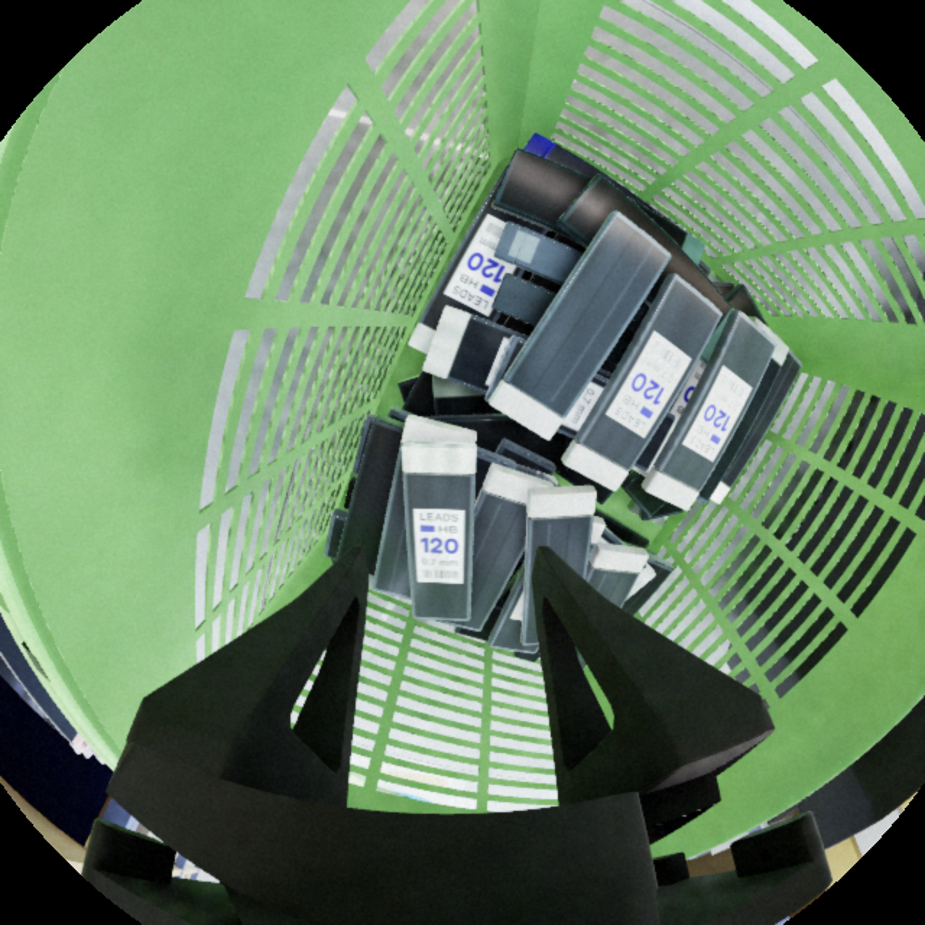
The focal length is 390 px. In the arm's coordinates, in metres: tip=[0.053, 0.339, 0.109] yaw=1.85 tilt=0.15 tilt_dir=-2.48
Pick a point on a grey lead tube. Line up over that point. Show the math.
Grey lead tube: at (587, 318)
Going straight down, the gripper lands at: (458, 476)
Offset right in the picture ~ 0.052 m
Offset up in the picture ~ 0.068 m
Picture right, in the arm's axes = (cos(yaw), sin(yaw)) = (cos(1.85), sin(1.85)) = (-0.276, 0.961)
Picture up, in the arm's axes = (-sin(yaw), cos(yaw)) = (-0.961, -0.276)
Move = offset right * picture right + offset up * picture up = 0.052 * (-0.276, 0.961) + 0.068 * (-0.961, -0.276) = (-0.080, 0.031) m
Target = tip + move = (0.053, 0.339) + (-0.080, 0.031) = (-0.027, 0.370) m
Distance to move = sqrt((-0.080)**2 + 0.031**2) = 0.086 m
Already lined up (within 0.02 m)? 0.086 >= 0.02, so no
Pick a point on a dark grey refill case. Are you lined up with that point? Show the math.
Dark grey refill case: at (531, 198)
Going straight down, the gripper lands at: (458, 476)
Offset right in the picture ~ 0.029 m
Offset up in the picture ~ 0.122 m
Picture right, in the arm's axes = (cos(yaw), sin(yaw)) = (cos(1.85), sin(1.85)) = (-0.276, 0.961)
Picture up, in the arm's axes = (-sin(yaw), cos(yaw)) = (-0.961, -0.276)
Move = offset right * picture right + offset up * picture up = 0.029 * (-0.276, 0.961) + 0.122 * (-0.961, -0.276) = (-0.125, -0.006) m
Target = tip + move = (0.053, 0.339) + (-0.125, -0.006) = (-0.072, 0.333) m
Distance to move = sqrt((-0.125)**2 + (-0.006)**2) = 0.125 m
Lined up (within 0.02 m)? 0.125 >= 0.02, so no
